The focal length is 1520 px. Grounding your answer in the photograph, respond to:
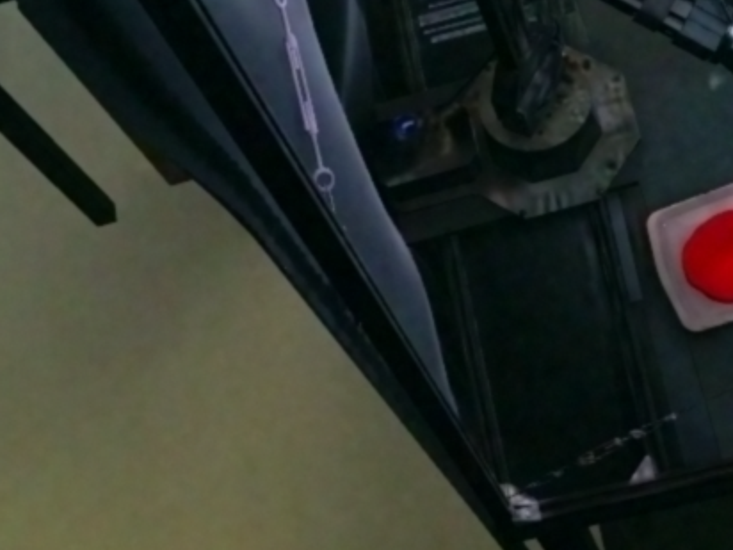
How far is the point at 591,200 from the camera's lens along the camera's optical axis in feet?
5.532

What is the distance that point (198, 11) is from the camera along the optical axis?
66.5 centimetres

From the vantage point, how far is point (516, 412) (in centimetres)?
165.4

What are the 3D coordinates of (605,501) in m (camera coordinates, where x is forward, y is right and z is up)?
(1.576, 0.250, -0.236)

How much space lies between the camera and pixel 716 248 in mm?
1655

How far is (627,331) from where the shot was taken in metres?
1.643

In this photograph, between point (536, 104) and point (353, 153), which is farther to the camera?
point (536, 104)

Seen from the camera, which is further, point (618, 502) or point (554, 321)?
point (554, 321)

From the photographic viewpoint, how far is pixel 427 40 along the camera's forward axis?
184.8 cm

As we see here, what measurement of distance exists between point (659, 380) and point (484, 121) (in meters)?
0.338

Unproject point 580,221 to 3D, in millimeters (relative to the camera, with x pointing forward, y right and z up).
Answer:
(1717, 241, 60)

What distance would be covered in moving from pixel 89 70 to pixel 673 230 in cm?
112.0

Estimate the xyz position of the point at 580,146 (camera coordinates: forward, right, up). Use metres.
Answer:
(1.671, 0.234, 0.139)

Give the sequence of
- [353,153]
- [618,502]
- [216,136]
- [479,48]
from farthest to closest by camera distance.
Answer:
1. [479,48]
2. [618,502]
3. [353,153]
4. [216,136]

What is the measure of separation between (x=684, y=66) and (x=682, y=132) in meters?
0.083

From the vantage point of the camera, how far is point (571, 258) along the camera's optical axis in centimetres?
170.3

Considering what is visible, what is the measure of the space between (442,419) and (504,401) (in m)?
0.446

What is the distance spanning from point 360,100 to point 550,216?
0.280 m

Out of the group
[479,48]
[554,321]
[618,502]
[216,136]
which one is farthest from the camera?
[479,48]

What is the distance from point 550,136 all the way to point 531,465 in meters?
0.355

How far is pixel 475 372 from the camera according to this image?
1667 millimetres

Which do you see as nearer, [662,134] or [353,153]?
[353,153]

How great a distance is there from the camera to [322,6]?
62.54 inches
